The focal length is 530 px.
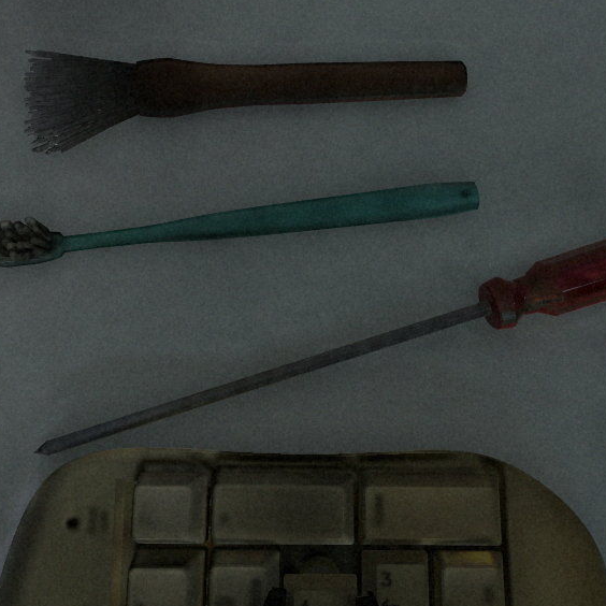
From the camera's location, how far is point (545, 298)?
158 millimetres

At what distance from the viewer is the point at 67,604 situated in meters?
0.133

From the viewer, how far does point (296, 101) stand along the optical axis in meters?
0.184

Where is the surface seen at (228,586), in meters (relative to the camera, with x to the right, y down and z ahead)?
(-0.018, 0.069, 0.129)

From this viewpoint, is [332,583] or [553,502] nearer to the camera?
[332,583]

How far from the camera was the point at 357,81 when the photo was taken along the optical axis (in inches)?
7.15

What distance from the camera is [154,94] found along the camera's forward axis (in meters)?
0.179

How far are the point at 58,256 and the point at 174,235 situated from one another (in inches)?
1.51

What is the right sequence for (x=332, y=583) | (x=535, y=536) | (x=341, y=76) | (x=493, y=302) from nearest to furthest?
(x=332, y=583), (x=535, y=536), (x=493, y=302), (x=341, y=76)

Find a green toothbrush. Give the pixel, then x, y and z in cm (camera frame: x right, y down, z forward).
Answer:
[18,248], at (-8.8, -1.7, 16.6)

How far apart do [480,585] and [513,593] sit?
1.2cm

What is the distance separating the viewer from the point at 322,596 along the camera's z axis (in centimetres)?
11.3

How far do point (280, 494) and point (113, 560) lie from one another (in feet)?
0.154

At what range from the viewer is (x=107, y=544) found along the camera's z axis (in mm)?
136

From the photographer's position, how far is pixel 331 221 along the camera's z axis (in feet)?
0.573

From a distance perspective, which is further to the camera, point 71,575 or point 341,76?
point 341,76

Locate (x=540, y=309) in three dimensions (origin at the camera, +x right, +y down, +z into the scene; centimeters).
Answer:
(7.3, 0.2, 16.1)

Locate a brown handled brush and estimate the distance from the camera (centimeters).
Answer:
[98, 89], 18.1 centimeters

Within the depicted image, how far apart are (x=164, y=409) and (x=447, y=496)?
8.4 cm
